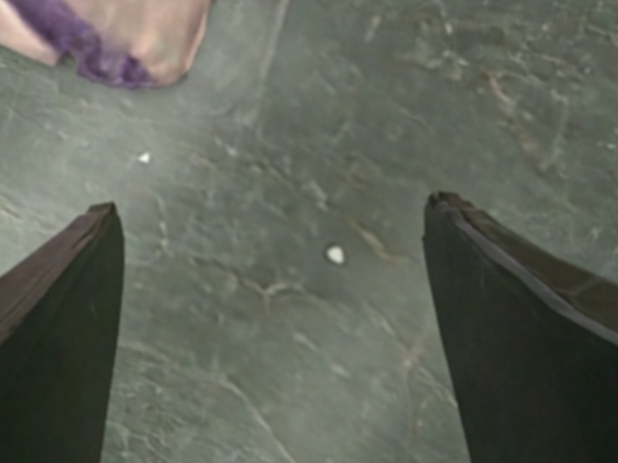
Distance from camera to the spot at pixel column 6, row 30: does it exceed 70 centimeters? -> no
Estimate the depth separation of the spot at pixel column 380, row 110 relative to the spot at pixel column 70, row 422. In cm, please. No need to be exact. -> ~23 centimeters
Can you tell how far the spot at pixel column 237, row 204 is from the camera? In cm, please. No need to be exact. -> ~35 centimeters
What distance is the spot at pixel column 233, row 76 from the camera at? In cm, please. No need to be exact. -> ~35 centimeters
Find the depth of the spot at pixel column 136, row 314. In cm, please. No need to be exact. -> ~36 centimeters
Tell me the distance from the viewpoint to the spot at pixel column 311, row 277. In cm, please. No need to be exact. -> ~35 centimeters
